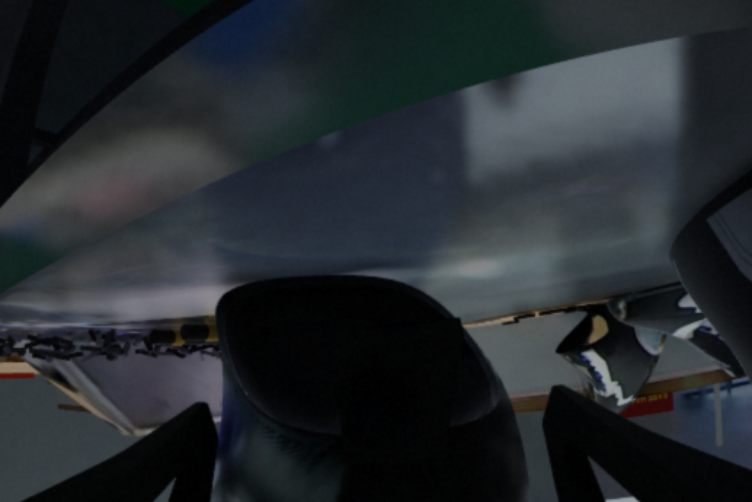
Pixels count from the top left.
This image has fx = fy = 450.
Operator: How far do the fingertips need to slide left or right to match up with the spot at pixel (297, 341)? Give it in m.
Robot: left by 0.022
Operator: how far left-right is the spot at pixel (694, 326) relative to the hand
Give it in m.
Robot: right by 0.339
Operator: sideways move needed to align with the spot at pixel (287, 363)? Give it in m.
Robot: left by 0.024
Operator: Along the gripper's pointing direction, how far is the fingertip plane from the spot at pixel (297, 341)? Give it in m. Digits only.
Robot: 0.022
